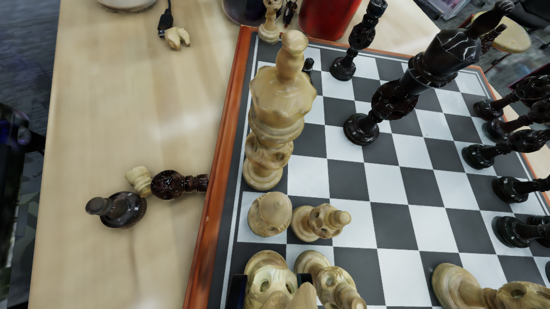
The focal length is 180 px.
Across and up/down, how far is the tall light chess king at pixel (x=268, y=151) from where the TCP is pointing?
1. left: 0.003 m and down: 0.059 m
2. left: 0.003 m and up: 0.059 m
2.
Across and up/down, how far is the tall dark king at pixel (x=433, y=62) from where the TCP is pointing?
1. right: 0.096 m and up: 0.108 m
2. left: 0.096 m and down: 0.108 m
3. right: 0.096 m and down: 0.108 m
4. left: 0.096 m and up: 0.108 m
1.
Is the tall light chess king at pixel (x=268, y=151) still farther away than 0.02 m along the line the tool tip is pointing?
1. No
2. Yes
2.
